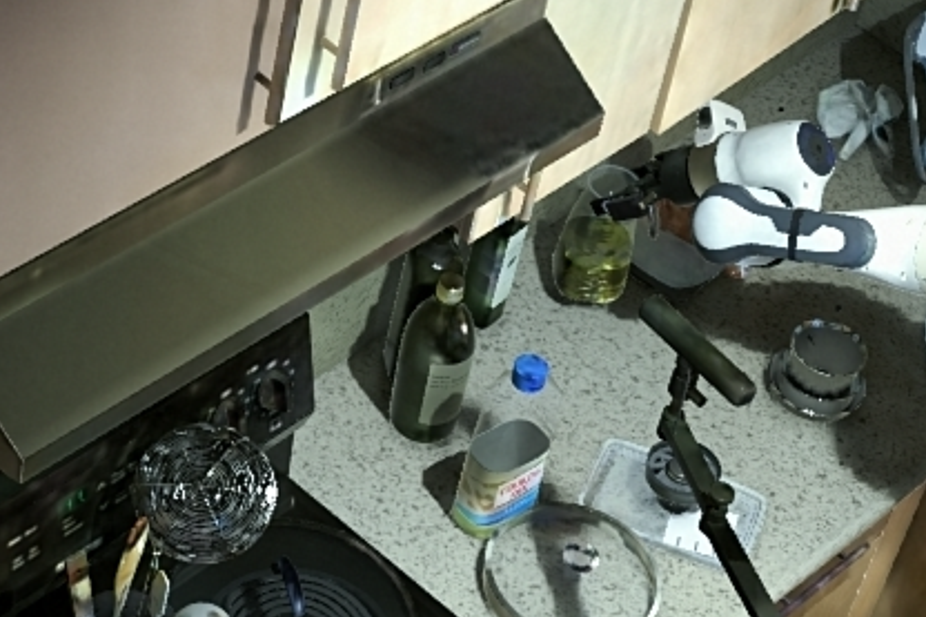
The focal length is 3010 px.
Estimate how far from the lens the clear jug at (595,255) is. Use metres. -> Approximately 3.95m
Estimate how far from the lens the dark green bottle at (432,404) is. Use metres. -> Approximately 3.77m
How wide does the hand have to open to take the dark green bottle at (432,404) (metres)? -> Approximately 0.09m
